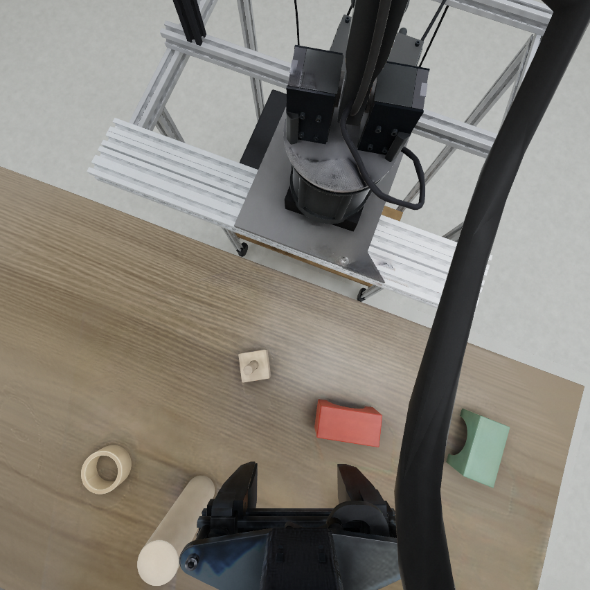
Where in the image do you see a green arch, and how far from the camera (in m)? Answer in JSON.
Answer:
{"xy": [479, 457], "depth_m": 0.254}

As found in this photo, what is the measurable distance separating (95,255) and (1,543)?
1.021 ft

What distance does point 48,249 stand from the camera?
319 millimetres

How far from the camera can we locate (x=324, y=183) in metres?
0.226

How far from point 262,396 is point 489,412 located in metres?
0.248

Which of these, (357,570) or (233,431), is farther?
(233,431)

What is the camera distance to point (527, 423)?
0.946ft

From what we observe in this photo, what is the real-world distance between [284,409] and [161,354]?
149mm

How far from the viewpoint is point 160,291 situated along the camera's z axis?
0.311 meters

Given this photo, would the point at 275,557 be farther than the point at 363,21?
No

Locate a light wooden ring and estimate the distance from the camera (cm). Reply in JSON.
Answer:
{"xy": [99, 487], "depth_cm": 26.4}

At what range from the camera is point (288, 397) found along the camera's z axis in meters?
0.292

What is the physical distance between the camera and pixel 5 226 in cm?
32.4

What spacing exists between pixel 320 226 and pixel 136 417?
0.972 ft

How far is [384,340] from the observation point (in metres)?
0.303

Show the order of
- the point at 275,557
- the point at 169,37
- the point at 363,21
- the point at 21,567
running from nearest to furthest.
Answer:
the point at 275,557
the point at 363,21
the point at 21,567
the point at 169,37

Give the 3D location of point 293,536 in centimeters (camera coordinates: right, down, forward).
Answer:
(-0.1, 10.1, 10.9)

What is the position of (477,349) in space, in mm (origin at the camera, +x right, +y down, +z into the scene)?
(203, 62, 301)

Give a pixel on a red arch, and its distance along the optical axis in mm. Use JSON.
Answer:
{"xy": [365, 420], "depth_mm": 259}

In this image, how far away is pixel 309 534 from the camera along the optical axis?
11.0cm
